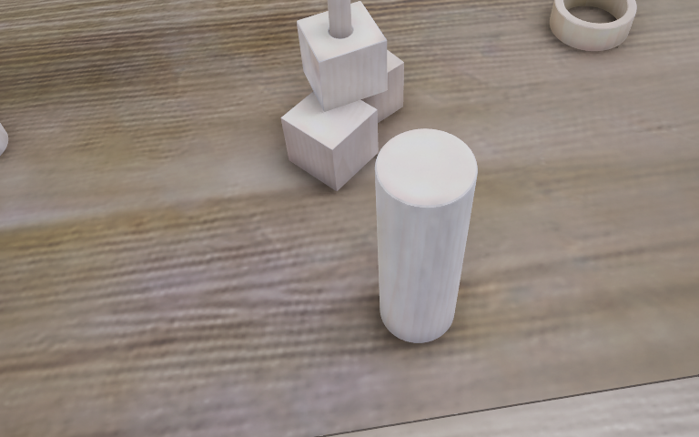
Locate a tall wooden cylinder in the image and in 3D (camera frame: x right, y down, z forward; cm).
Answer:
[424,290], at (2.5, 2.4, 22.5)

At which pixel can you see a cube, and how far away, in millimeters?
(359, 73), 282 millimeters

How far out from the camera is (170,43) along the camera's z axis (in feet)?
1.207

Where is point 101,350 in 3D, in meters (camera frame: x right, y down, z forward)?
(-0.098, 0.052, 0.265)

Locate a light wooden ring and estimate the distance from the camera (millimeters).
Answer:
[599, 39], 340 millimeters

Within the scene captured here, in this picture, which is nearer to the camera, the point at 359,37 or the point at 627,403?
the point at 627,403

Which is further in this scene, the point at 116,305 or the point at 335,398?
the point at 116,305

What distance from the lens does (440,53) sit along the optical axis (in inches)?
13.88

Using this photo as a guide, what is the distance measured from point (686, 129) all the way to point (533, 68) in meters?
0.078

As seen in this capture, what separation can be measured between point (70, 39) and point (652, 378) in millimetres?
335

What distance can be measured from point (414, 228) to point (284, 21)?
21.8cm

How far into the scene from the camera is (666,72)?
336 millimetres

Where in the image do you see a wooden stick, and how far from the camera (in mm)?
[339, 26], 272 mm

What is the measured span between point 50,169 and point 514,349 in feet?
0.744

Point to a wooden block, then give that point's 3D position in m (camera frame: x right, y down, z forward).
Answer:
(320,148), at (-0.012, -0.030, 0.286)

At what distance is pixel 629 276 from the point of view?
0.892 ft

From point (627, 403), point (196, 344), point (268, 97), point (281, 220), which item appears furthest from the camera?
point (268, 97)

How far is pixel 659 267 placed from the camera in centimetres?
27.4

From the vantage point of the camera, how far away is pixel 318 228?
0.293 m

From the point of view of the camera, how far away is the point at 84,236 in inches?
11.69

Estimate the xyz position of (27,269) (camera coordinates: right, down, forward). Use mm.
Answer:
(-138, 22, 289)

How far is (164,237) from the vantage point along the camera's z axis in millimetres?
295
